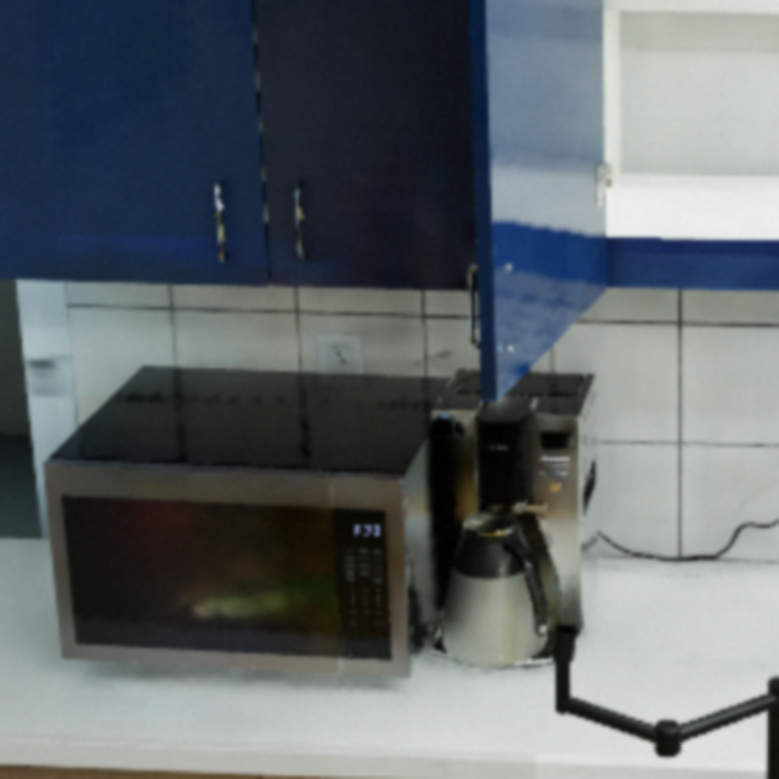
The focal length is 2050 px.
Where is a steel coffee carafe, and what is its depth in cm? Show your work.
Location: (487, 570)
Endpoints: (496, 536), (496, 667)
Size in pixels = 667 - 536 = 131 px
True size ~ 19.2 cm
Depth = focal length * true size / size in pixels = 2050 * 19.2 / 131 = 300.5 cm
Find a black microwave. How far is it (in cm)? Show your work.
Location: (308, 517)
Endpoints: (48, 509), (435, 528)
Size in pixels = sqrt((435 - 48)**2 + (528 - 509)**2) = 387 px
True size ~ 53.8 cm
Depth = focal length * true size / size in pixels = 2050 * 53.8 / 387 = 285.0 cm
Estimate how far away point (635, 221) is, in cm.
285.8
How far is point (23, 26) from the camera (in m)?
2.730
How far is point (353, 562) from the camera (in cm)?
283.2
